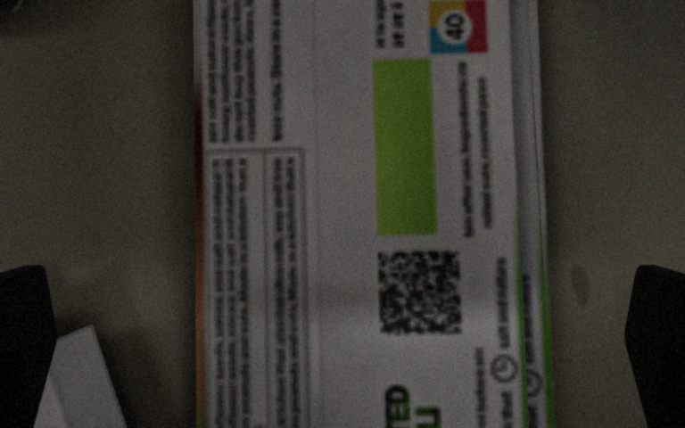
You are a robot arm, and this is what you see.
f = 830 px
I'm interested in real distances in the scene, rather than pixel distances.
What is the Euclidean distance between the point at (x=620, y=222) and the point at (x=434, y=56)? Tell me briefly.
About 0.065 metres apart.
What's the camera depth reading for the point at (x=492, y=276)? Tell me briefly.
About 0.197 metres from the camera.
What is the distance between the point at (x=308, y=109) and the point at (x=350, y=257), measured point to point? Tell me briefly.
About 0.038 metres, straight-line.
how far is the point at (x=438, y=20) from the point at (x=680, y=414) in real life
Tell me briefly.
0.118 metres or so.
